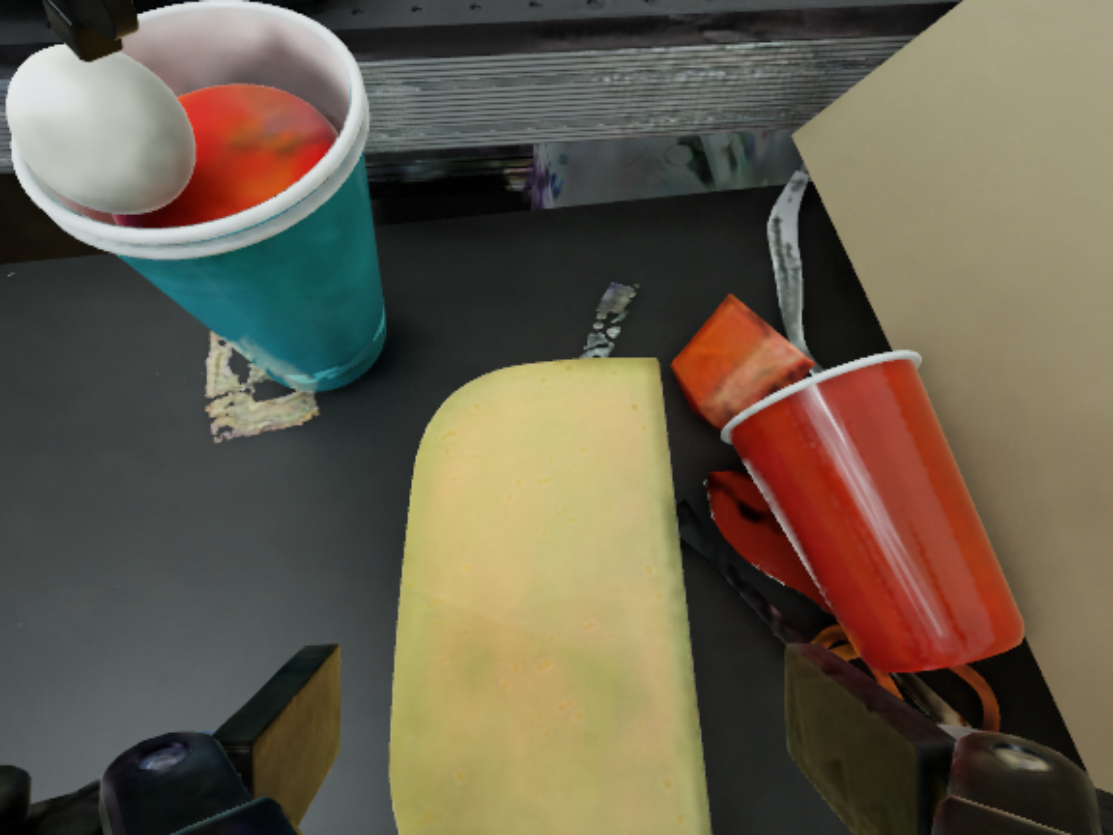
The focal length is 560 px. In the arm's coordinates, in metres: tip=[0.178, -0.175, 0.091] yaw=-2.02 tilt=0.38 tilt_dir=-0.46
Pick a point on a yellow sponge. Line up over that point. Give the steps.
Yellow sponge: at (592, 619)
Where the gripper would land: (552, 667)
Error right in the picture ≈ 0.010 m
Error up in the picture ≈ 0.011 m
Picture right, in the arm's axes = (cos(yaw), sin(yaw)) = (cos(-2.02), sin(-2.02)) = (-0.434, -0.901)
Picture up, in the arm's axes = (-sin(yaw), cos(yaw)) = (0.901, -0.434)
Move = error right × picture right + error up × picture up = 0.010 × (-0.434, -0.901) + 0.011 × (0.901, -0.434) = (0.006, -0.014) m
Goal = tip + move = (0.178, -0.175) + (0.006, -0.014) = (0.184, -0.189) m
Length of the move = √(0.006² + (-0.014)²) = 0.015 m
Lined up before the move (within 0.02 m)? 0.015 < 0.02, so yes
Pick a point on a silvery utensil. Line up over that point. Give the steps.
Silvery utensil: at (779, 219)
Where the gripper would land: (552, 667)
Error right in the picture ≈ 0.129 m
Error up in the picture ≈ 0.216 m
Picture right, in the arm's axes = (cos(yaw), sin(yaw)) = (cos(-2.02), sin(-2.02)) = (-0.434, -0.901)
Picture up, in the arm's axes = (-sin(yaw), cos(yaw)) = (0.901, -0.434)
Move = error right × picture right + error up × picture up = 0.129 × (-0.434, -0.901) + 0.216 × (0.901, -0.434) = (0.139, -0.210) m
Goal = tip + move = (0.178, -0.175) + (0.139, -0.210) = (0.317, -0.385) m
Length of the move = √(0.139² + (-0.210)²) = 0.252 m
Lined up before the move (within 0.02 m)? 0.252 ≥ 0.02, so no
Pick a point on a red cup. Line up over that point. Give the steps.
Red cup: at (839, 437)
Where the gripper would land: (552, 667)
Error right in the picture ≈ 0.096 m
Error up in the picture ≈ 0.068 m
Picture right, in the arm's axes = (cos(yaw), sin(yaw)) = (cos(-2.02), sin(-2.02)) = (-0.434, -0.901)
Picture up, in the arm's axes = (-sin(yaw), cos(yaw)) = (0.901, -0.434)
Move = error right × picture right + error up × picture up = 0.096 × (-0.434, -0.901) + 0.068 × (0.901, -0.434) = (0.020, -0.116) m
Goal = tip + move = (0.178, -0.175) + (0.020, -0.116) = (0.198, -0.291) m
Length of the move = √(0.020² + (-0.116)²) = 0.118 m
Lined up before the move (within 0.02 m)? 0.118 ≥ 0.02, so no
